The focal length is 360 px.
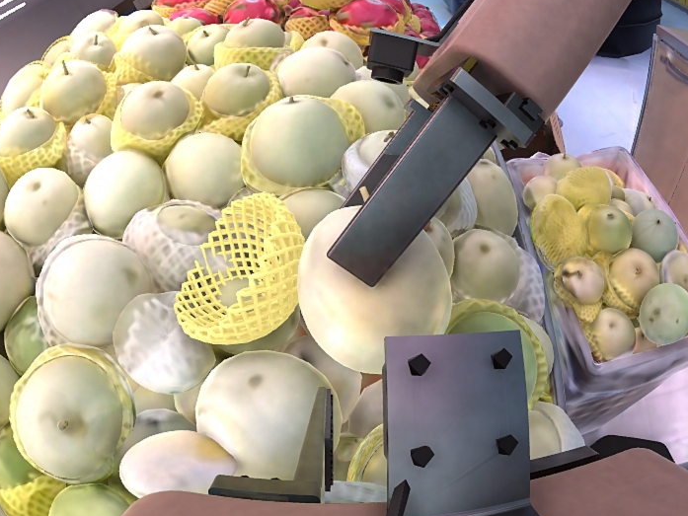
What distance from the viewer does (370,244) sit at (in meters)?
0.152

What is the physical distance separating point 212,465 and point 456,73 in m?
0.221

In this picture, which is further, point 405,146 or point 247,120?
point 247,120

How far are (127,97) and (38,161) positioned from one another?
0.397 feet

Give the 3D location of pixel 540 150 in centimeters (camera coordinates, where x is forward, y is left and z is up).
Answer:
(156.3, -99.6, 54.1)

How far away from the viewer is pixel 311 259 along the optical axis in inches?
7.21

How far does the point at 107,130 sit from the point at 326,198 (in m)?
0.273

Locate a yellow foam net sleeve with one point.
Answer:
(234, 326)

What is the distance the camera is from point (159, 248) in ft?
0.864

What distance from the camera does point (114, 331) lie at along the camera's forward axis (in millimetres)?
219

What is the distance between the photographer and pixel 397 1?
0.578 m

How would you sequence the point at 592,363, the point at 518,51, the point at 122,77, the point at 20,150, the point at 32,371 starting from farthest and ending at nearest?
1. the point at 592,363
2. the point at 122,77
3. the point at 20,150
4. the point at 32,371
5. the point at 518,51

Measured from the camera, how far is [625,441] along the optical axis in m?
0.815

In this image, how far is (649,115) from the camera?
1.165 m

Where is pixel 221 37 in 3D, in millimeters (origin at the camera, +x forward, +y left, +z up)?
(444, 181, 331)

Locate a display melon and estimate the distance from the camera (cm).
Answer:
[0, 289], 20.6 cm

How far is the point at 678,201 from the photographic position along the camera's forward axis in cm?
107.3

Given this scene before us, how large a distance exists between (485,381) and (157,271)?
0.903 ft

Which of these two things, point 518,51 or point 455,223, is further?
point 455,223
